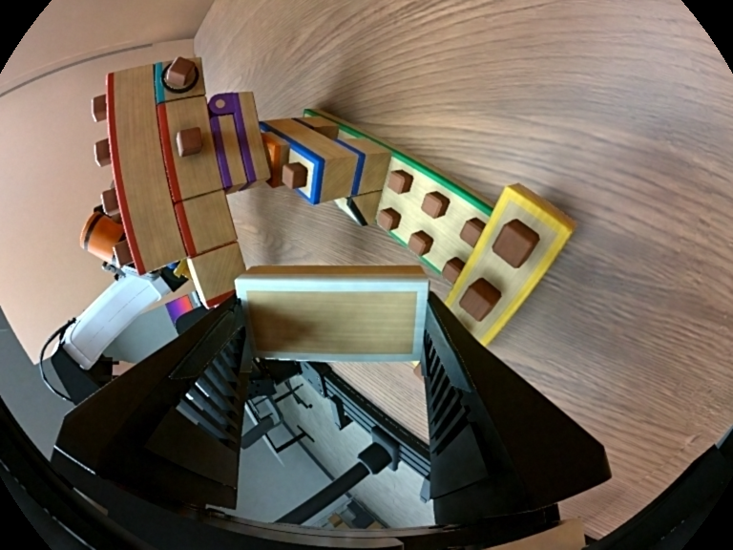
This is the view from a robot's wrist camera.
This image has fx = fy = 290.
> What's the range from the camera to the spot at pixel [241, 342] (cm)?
9.1cm or so.
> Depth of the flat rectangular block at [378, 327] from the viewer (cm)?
9.3cm, roughly.
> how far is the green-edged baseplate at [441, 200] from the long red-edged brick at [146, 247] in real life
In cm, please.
Close to 17.3cm.
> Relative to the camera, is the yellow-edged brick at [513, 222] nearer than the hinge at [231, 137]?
yes
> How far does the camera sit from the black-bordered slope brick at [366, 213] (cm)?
Somewhere near 21.7cm.
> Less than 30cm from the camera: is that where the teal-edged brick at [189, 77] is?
yes
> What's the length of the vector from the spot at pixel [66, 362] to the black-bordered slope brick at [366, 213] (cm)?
That's roughly 41.0cm.
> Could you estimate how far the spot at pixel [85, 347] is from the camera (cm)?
Estimated at 23.7cm.
